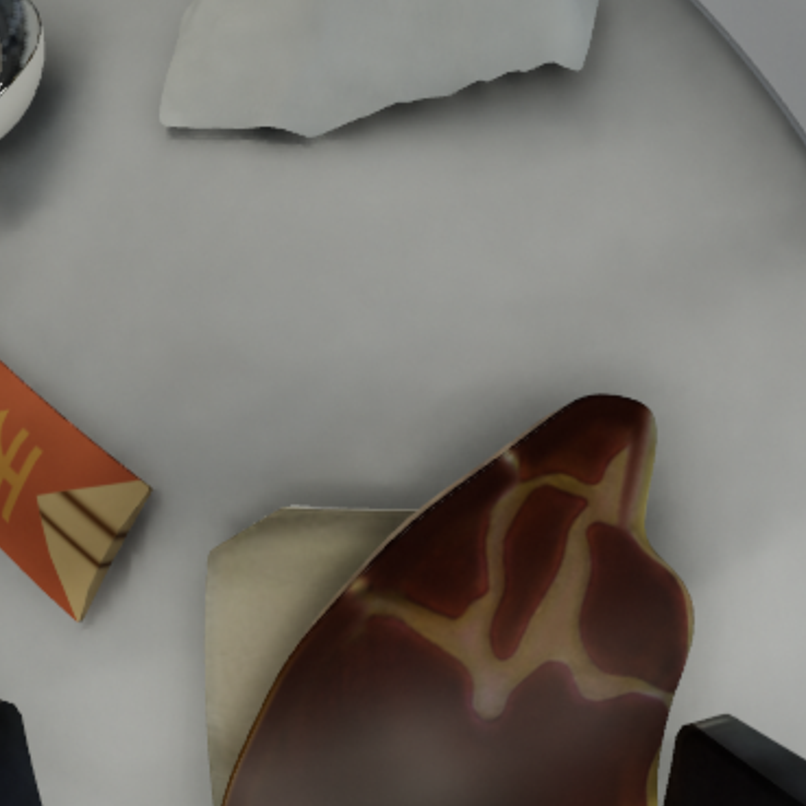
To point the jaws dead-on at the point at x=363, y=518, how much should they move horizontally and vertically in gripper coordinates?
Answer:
0.3 cm right and 3.4 cm up
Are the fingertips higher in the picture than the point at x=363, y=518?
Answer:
no
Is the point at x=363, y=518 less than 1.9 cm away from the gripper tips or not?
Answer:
no
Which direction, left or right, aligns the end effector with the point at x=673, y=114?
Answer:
right
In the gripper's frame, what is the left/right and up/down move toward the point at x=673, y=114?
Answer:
6.6 cm right and 11.2 cm up
